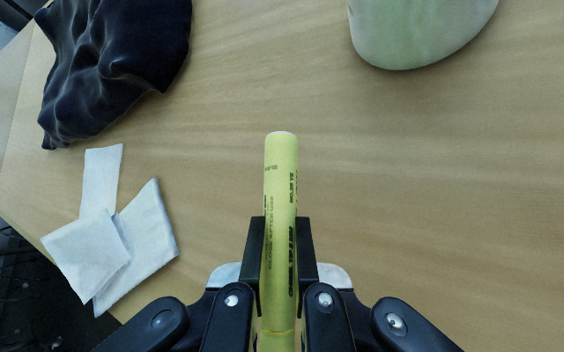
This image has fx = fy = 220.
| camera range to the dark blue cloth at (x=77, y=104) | 378 mm |
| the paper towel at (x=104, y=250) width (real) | 105 mm |
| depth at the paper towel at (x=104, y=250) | 311 mm |
